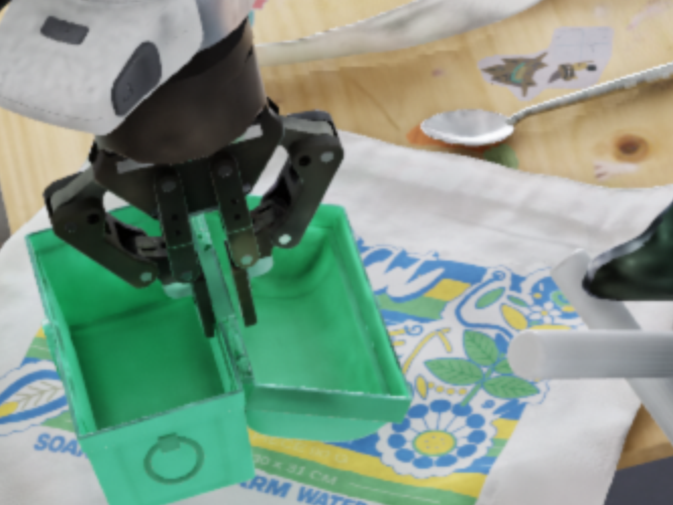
How far does the camera sit from the spot at pixel 63,112? Tell me briefly.
Answer:
About 1.51 m from the camera.
distance from the silver spoon @ 443,128 to the spot at pixel 657,170? Tell me briefly.
Answer:
Just about 0.11 m.
need distance the spot at pixel 669,63 to the spot at pixel 441,495
Tell me briefly.
Answer:
0.31 m
I want to know how far the silver spoon @ 443,128 is from the camera. Tell me briefly.
Answer:
About 1.91 m.
How far is the spot at pixel 453,5 from where the picture was taken? Tell me briefly.
Answer:
Looks like 1.97 m.
